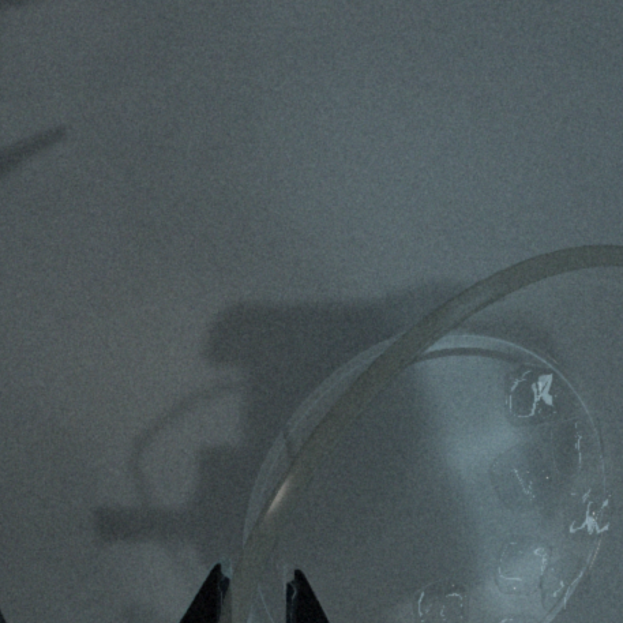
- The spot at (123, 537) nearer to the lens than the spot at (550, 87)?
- Yes
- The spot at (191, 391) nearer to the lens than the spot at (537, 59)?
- Yes
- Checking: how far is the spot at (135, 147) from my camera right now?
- Around 220 mm
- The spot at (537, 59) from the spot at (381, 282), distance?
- Around 175 mm
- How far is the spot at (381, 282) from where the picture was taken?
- Around 235 mm
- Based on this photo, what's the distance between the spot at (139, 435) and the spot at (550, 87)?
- Around 293 mm
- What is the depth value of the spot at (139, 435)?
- Around 214 mm
